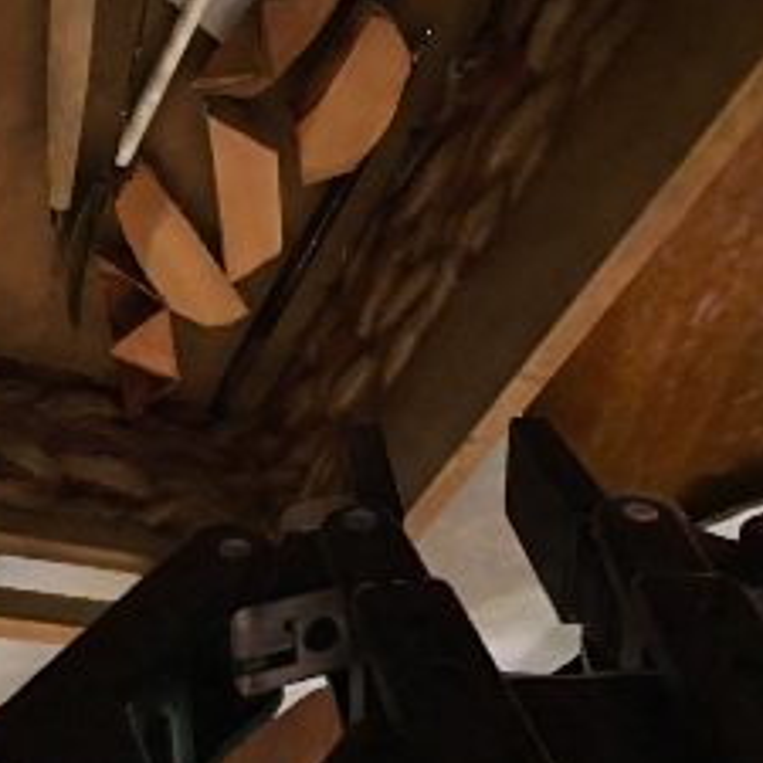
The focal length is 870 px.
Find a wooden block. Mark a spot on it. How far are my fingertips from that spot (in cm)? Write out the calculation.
Where the fingertips would meet: at (442, 465), depth: about 17.1 cm
Wooden block: at (252, 239), depth: about 29.0 cm
Forward = object depth - fingertip depth = 29.0 - 17.1 = 11.9 cm
Right of the fingertips: about -4.1 cm
Down from the fingertips: about -6.4 cm
Straight-line distance = sqrt(forward^2 + right^2 + down^2) = sqrt(11.9^2 + (-4.1)^2 + (-6.4)^2) = 14.1 cm
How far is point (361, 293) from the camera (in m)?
0.31
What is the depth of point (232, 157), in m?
0.27
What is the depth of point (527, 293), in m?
0.23
